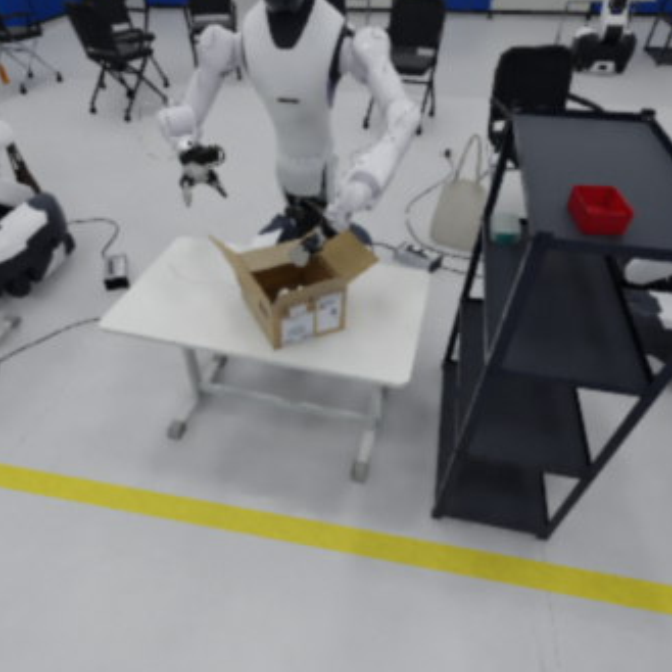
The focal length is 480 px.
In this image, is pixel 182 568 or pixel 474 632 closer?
pixel 474 632

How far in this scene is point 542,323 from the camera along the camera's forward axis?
4.474 feet

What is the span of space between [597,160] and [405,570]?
1.288 m

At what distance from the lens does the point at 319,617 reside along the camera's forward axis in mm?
1365

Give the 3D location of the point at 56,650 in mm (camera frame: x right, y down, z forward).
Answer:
(-828, 929, 1253)

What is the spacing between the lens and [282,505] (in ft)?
5.450

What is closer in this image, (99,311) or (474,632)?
(474,632)

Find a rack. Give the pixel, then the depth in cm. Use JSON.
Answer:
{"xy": [503, 385], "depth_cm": 166.4}

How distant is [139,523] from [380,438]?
3.176 ft

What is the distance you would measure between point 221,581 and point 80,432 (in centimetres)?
91.4

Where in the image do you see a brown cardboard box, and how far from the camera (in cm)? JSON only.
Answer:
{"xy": [311, 303], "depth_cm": 138.5}

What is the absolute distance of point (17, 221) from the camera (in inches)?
99.35

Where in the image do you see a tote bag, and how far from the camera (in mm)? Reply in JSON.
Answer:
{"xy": [448, 219], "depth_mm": 2998}

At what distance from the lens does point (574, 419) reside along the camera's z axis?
1.554 m

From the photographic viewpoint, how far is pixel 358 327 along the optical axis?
4.984 feet

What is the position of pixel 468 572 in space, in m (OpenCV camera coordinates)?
(0.428, 0.777, 1.498)

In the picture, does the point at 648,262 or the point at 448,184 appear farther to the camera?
the point at 448,184

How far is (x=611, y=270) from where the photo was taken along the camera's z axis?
1.562 meters

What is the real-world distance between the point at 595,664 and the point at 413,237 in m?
2.441

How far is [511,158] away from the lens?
2911mm
